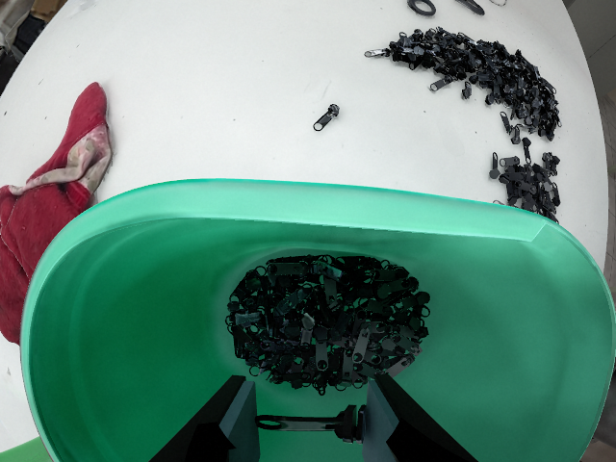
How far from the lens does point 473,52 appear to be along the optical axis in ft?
0.812

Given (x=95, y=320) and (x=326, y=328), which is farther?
(x=326, y=328)

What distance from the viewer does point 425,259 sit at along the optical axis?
0.158 m

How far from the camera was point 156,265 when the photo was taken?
0.338ft

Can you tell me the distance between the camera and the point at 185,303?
14.5 centimetres

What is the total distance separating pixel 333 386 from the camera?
0.662 ft

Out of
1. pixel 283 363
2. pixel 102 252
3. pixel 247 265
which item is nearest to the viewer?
pixel 102 252

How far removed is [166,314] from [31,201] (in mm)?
261

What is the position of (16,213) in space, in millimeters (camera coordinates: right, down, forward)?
(-335, -20, 185)

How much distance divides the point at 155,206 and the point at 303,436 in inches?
5.93

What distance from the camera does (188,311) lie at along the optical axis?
0.148 metres

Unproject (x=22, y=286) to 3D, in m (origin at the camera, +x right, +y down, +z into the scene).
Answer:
(-0.349, 0.068, 0.198)

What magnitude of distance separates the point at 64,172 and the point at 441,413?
40.5 cm

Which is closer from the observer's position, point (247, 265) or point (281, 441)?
point (281, 441)

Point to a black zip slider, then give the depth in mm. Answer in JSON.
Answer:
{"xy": [343, 427], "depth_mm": 60}

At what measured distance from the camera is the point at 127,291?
0.093m

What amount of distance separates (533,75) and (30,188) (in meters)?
0.640

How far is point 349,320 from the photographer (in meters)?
0.192
